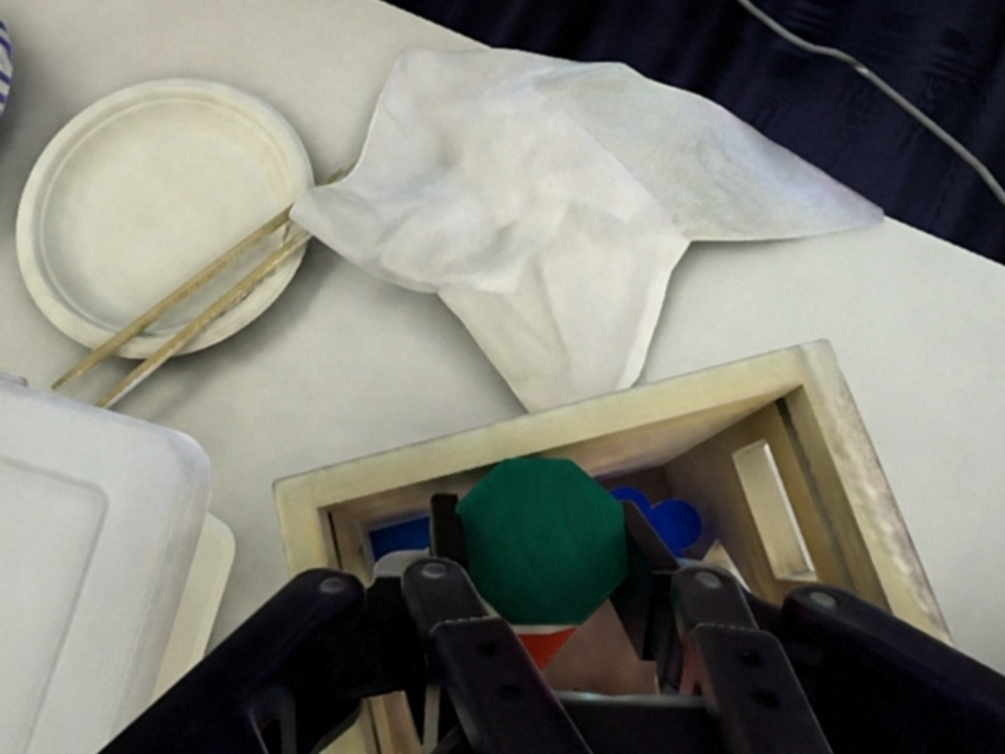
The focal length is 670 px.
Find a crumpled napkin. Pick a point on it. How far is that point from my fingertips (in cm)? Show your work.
Where the fingertips would meet: at (527, 528), depth: about 17.1 cm
Crumpled napkin: at (573, 267), depth: about 28.8 cm
Ahead = object depth - fingertip depth = 28.8 - 17.1 = 11.7 cm
Right of the fingertips: about 4.0 cm
Down from the fingertips: about -9.3 cm
Distance = sqrt(ahead^2 + right^2 + down^2) = sqrt(11.7^2 + 4.0^2 + (-9.3)^2) = 15.5 cm
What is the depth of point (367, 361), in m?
0.320
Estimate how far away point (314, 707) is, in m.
0.120
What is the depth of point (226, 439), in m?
0.319
